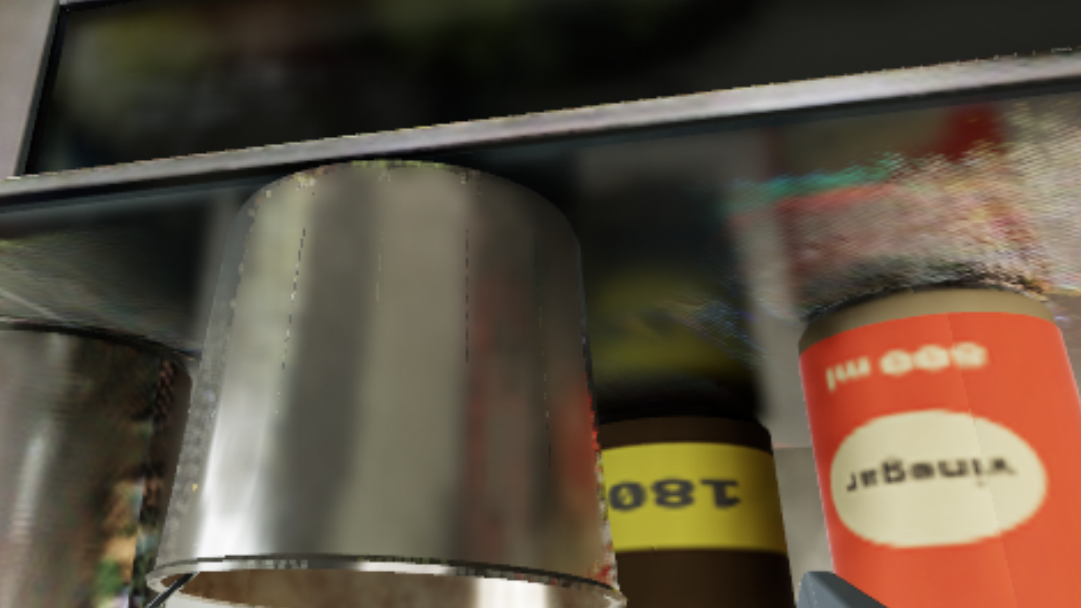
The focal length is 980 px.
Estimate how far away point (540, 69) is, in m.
0.347
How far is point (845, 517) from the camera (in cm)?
21.0
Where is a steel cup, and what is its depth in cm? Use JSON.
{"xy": [434, 471], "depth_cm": 13.6}
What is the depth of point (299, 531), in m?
0.132
